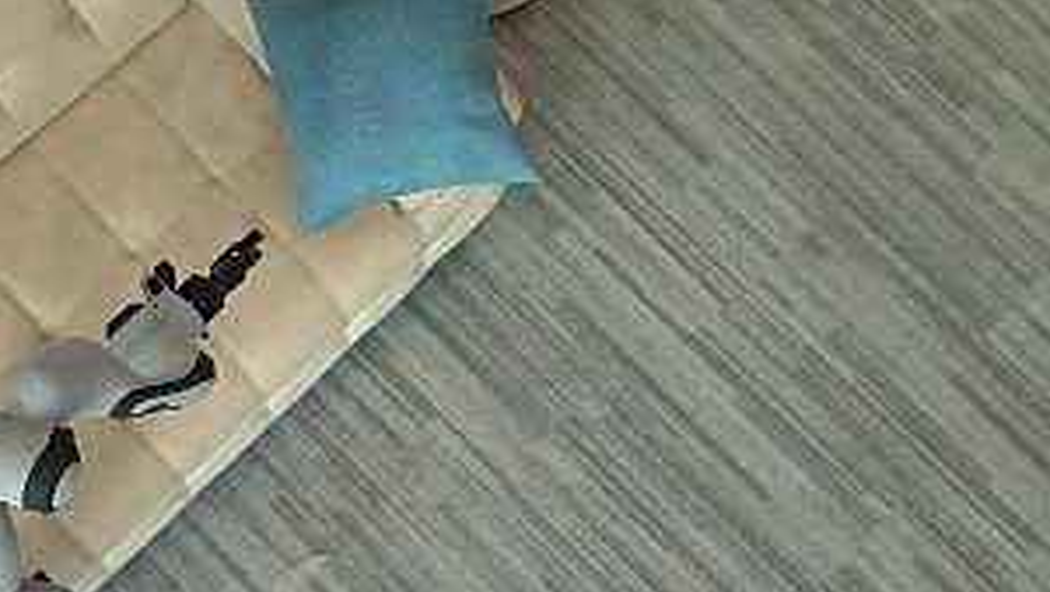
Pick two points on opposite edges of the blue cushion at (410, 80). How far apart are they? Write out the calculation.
True size ≈ 36.8 cm
Opposite edges: (282, 111), (493, 61)
Size in pixels = √((493 − 282)² + (111 − 61)²) = 217 px
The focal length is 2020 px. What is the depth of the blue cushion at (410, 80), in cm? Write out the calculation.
Distance from the camera = focal length × true size ÷ size in pixels = 2020 × 36.8 ÷ 217 = 342.6 cm
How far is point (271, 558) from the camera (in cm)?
374.5
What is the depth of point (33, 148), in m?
3.557
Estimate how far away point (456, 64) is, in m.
3.342
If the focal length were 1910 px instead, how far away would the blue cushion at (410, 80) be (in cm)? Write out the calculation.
Distance from the camera = focal length × true size ÷ size in pixels = 1910 × 36.8 ÷ 217 = 323.9 cm
